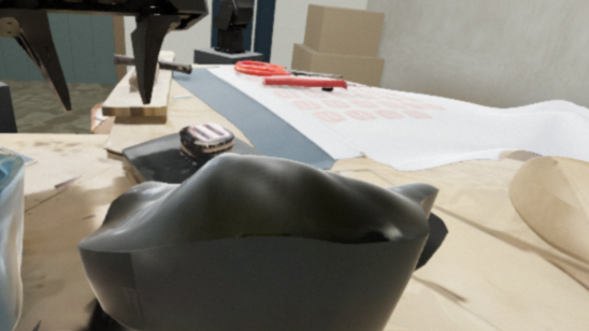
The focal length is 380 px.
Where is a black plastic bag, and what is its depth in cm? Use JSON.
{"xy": [296, 236], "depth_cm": 13.9}
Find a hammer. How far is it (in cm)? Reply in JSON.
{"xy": [188, 69], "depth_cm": 67.8}
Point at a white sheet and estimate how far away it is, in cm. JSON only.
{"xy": [341, 149], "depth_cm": 43.1}
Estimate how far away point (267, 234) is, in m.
0.140
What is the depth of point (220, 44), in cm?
105.5
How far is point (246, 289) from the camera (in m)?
0.152
